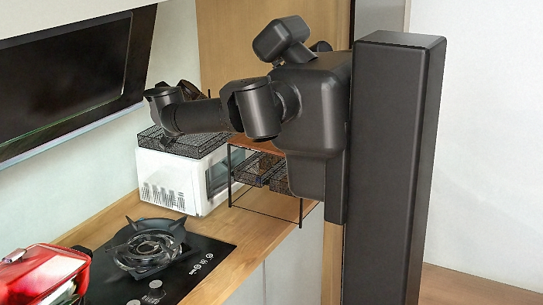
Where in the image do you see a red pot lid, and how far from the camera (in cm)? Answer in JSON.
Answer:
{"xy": [13, 288], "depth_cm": 131.9}

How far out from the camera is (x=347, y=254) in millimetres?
1501

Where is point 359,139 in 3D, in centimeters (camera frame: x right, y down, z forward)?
(21.2, -3.1, 135.7)

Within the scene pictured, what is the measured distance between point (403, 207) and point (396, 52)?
14.86 inches

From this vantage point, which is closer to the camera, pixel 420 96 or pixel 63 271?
pixel 420 96

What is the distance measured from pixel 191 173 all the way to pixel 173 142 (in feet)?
0.416

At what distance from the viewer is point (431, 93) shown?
50.31 inches

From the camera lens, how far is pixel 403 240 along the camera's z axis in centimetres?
139.2

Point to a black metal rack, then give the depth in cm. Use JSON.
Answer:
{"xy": [230, 175], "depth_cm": 200.3}

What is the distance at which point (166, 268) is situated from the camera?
5.635 ft

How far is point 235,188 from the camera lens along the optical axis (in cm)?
215.1

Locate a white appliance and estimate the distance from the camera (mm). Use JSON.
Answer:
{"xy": [190, 177], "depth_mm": 1932}

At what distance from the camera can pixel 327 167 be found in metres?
1.412

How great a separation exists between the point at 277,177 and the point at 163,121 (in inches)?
25.86

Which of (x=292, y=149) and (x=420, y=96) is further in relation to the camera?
(x=292, y=149)

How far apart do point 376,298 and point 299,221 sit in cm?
48.9

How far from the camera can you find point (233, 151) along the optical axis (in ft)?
6.829

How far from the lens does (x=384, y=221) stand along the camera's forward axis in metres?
1.401

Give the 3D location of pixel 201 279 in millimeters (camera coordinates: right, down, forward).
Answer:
(-210, 377, 1666)

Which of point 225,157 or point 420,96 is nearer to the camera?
point 420,96
